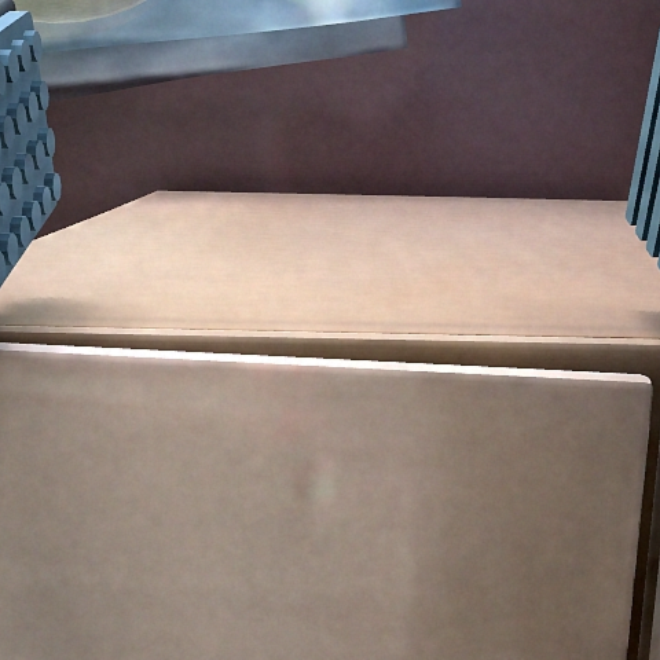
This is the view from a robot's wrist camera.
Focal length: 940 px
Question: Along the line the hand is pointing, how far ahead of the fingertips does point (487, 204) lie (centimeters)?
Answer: For the fingertips to be even with point (487, 204), the arm must advance 14.2 centimeters.

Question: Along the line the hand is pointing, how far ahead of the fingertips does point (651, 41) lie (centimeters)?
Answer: For the fingertips to be even with point (651, 41), the arm must advance 18.1 centimeters.

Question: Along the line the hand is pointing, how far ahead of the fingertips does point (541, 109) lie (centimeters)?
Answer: For the fingertips to be even with point (541, 109), the arm must advance 17.4 centimeters.

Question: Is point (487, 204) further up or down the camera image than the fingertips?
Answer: Point (487, 204) is further down in the camera image.

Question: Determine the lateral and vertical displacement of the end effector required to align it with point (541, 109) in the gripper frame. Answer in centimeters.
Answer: To center point (541, 109) on the tool axis, the gripper moves 6.1 centimeters right and 5.3 centimeters down.

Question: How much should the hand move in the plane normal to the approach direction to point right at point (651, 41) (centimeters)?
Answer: To line the gripper up with point (651, 41) in its own frame, it should move 9.3 centimeters right and 3.4 centimeters down.

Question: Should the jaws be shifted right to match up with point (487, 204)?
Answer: Yes.

